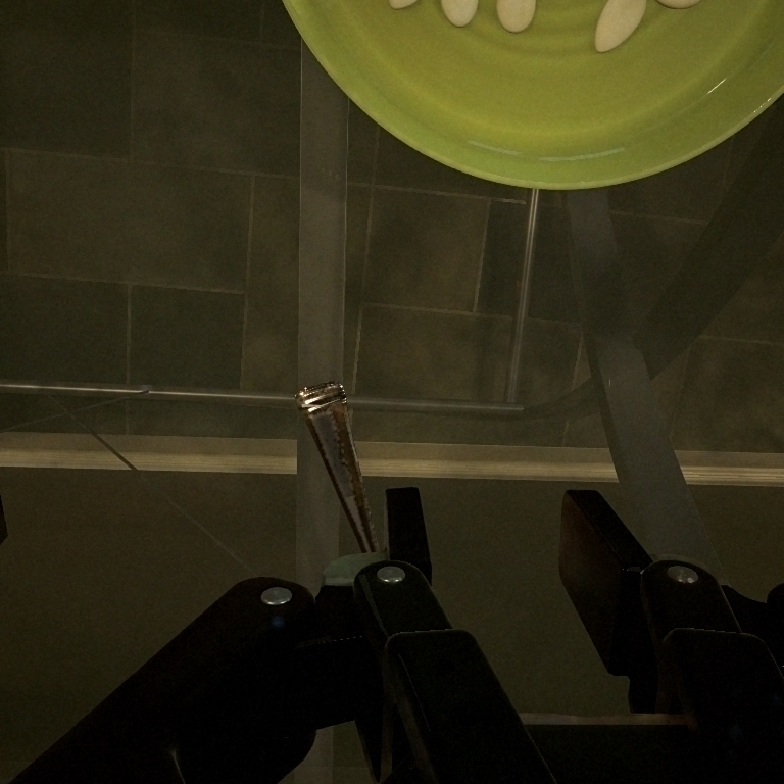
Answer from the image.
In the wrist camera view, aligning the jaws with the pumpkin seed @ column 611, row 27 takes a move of 5.0 centimetres right and 12.0 centimetres up.
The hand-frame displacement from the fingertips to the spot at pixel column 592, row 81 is 4.6 centimetres right, 10.5 centimetres up and 10.3 centimetres forward.
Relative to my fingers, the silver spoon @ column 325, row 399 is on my left.
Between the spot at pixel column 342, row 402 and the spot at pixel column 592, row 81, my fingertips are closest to the spot at pixel column 342, row 402.
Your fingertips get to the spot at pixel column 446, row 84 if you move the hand 0.1 centimetres left, 10.3 centimetres up and 10.3 centimetres forward.
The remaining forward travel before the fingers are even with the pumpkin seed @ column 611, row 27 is 10.1 centimetres.
